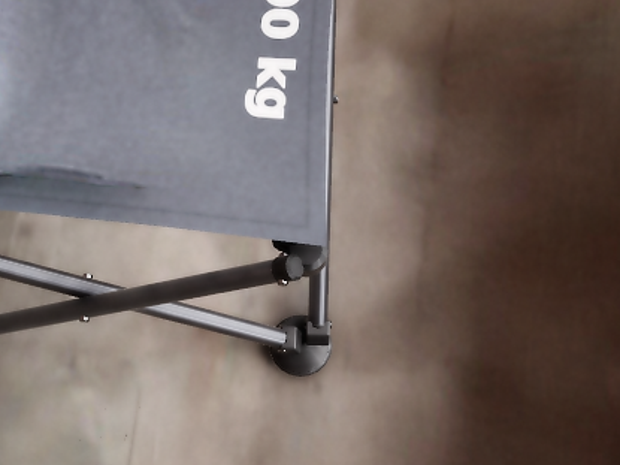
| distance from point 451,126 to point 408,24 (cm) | 8 |
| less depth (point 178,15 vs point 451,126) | point 178,15 |
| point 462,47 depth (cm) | 125 |
